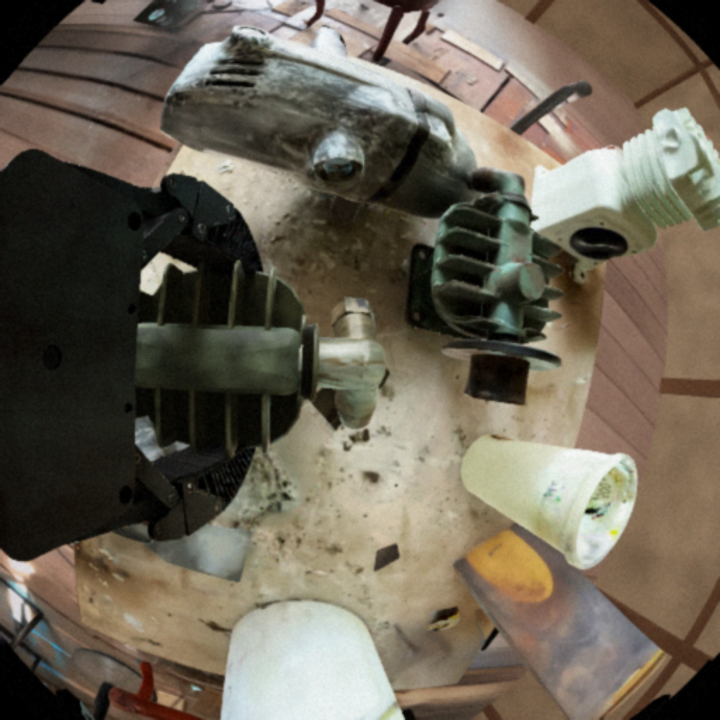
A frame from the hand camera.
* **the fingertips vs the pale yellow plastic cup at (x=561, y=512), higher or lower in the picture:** higher
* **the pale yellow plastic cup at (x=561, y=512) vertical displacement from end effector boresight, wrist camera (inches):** down by 4
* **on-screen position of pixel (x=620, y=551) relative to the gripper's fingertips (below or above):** below
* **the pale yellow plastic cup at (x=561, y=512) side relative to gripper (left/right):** right
